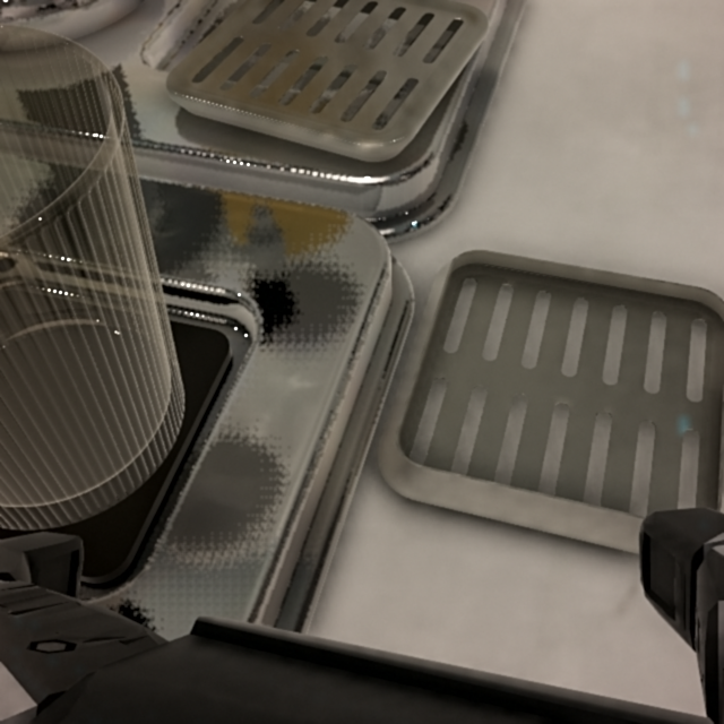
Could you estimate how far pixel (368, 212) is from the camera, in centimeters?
30.8 cm

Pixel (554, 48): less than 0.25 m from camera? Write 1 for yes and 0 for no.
0

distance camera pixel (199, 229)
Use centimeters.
28.5 cm

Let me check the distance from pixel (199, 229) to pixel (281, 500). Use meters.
0.109 m

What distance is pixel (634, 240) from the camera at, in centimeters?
30.7 cm

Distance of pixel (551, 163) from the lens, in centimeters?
33.6 cm

